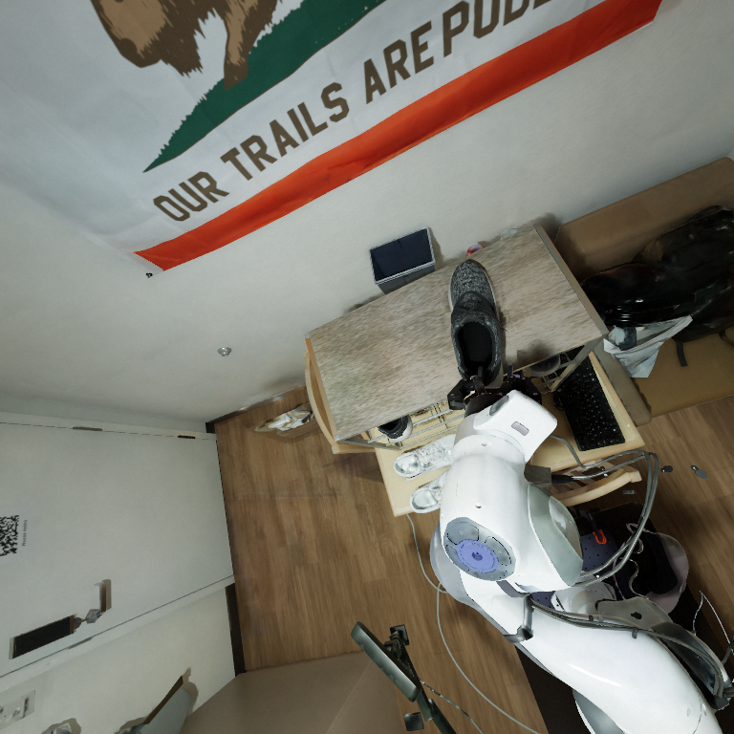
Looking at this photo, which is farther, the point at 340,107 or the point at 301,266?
the point at 301,266

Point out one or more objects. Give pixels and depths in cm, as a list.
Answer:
- shoe rack [369, 345]: 86.3 cm
- black keyboard [586, 395]: 122.7 cm
- grey plastic mailer bag [632, 347]: 127.9 cm

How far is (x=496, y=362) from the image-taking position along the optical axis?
0.670m

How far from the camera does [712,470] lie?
165.8cm

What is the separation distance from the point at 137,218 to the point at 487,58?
0.878 meters

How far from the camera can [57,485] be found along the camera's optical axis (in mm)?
1574

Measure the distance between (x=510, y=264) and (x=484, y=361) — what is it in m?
0.244

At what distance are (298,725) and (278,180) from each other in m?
1.945

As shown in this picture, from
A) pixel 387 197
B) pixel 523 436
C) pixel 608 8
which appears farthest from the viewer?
pixel 387 197

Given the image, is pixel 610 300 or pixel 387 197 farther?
pixel 610 300

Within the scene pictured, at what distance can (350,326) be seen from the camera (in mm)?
893

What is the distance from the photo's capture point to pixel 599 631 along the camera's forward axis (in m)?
0.446

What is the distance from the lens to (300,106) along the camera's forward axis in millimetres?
737

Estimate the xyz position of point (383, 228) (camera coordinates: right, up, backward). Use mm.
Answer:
(57, 471, -1195)

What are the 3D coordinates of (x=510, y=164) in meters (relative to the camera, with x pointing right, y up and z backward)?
(0.444, 0.623, -1.082)

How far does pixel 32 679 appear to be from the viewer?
4.223 feet

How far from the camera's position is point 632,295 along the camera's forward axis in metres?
1.285

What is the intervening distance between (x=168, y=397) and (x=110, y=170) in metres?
1.528
